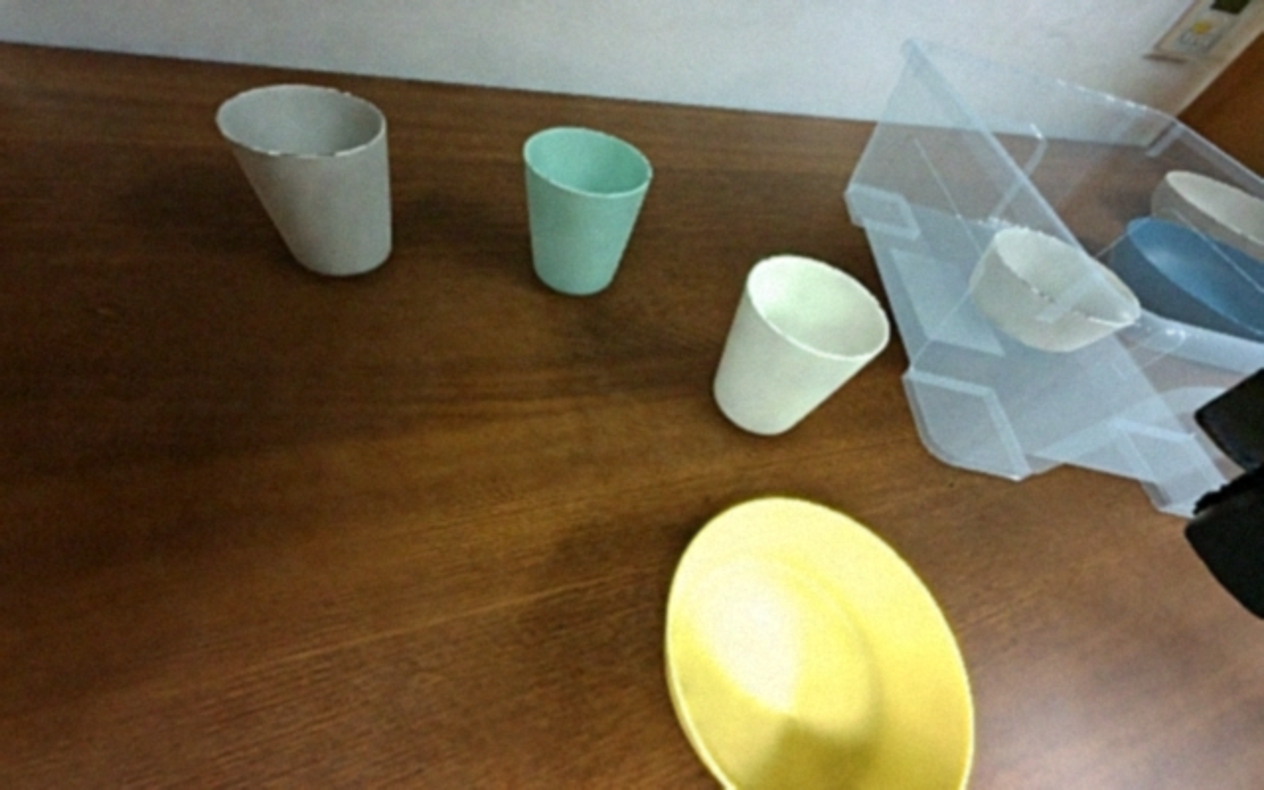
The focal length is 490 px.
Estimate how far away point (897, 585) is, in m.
0.21
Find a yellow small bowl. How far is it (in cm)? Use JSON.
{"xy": [794, 644], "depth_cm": 22.6}
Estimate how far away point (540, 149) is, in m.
0.31
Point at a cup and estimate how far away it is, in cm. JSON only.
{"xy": [822, 338], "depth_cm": 29.6}
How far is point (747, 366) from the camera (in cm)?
26.1
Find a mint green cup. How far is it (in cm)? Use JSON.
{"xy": [563, 204], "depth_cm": 27.7}
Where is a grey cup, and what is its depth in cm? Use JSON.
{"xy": [311, 158], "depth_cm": 24.0}
